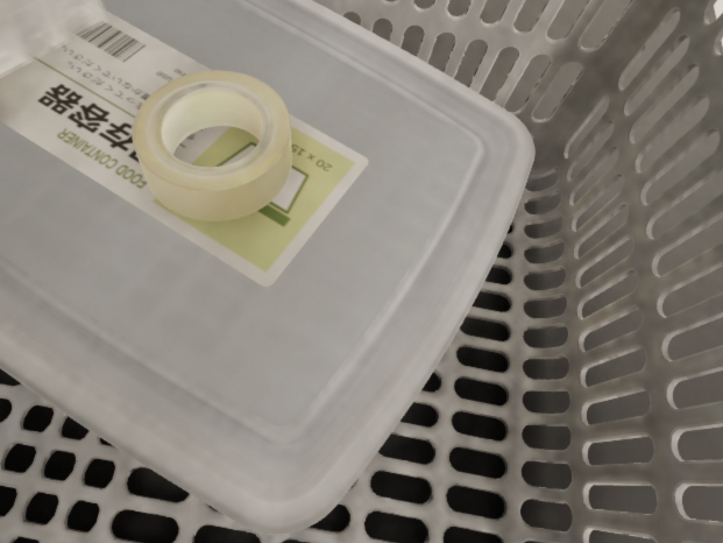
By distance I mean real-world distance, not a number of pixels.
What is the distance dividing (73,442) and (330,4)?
0.210 metres

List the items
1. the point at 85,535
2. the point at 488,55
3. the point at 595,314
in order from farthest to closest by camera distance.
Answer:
the point at 488,55 > the point at 595,314 > the point at 85,535

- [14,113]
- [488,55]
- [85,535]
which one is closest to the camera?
[14,113]

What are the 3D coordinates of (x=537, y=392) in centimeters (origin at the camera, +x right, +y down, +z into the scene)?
(7.8, 5.3, 21.9)

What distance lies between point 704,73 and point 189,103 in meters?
0.167

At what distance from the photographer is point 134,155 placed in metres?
0.145

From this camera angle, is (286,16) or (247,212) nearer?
(247,212)

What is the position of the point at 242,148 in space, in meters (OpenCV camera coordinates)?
(-0.036, -0.037, 0.150)

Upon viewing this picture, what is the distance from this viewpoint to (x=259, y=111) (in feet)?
0.452

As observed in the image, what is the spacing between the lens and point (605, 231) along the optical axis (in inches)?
10.32

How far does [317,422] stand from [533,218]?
0.175 metres

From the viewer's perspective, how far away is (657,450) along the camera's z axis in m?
0.150

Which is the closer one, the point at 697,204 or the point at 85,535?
the point at 85,535

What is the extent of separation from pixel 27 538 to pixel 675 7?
30.6 centimetres

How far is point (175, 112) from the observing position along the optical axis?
13.8 cm

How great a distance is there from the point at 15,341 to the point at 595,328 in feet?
0.625

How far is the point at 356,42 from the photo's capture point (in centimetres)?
17.9

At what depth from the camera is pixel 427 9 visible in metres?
0.220

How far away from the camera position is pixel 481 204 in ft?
0.506

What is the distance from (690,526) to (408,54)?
0.168 meters

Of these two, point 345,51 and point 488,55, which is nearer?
point 345,51

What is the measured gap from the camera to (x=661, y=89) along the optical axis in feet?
0.610

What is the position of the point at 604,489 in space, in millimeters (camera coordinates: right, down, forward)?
(100, 89, 204)
